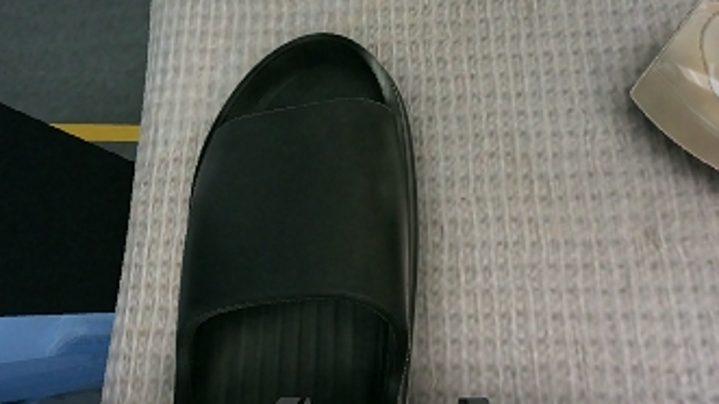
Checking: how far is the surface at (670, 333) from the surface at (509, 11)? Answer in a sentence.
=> The distance of the surface at (670, 333) from the surface at (509, 11) is about 184 millimeters.
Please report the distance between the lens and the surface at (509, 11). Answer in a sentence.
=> The z-distance from the camera to the surface at (509, 11) is 231 millimeters.
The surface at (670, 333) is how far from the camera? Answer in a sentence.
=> The range from the camera to the surface at (670, 333) is 180 millimeters.
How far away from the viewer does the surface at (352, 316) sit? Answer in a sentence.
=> The surface at (352, 316) is at a depth of 196 millimeters.
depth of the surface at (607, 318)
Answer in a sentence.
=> In this image, the depth of the surface at (607, 318) is roughly 187 millimeters.
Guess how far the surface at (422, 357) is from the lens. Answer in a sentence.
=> The image puts the surface at (422, 357) at a depth of 201 millimeters.
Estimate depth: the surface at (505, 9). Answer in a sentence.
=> Measured from the camera, the surface at (505, 9) is 232 millimeters away.
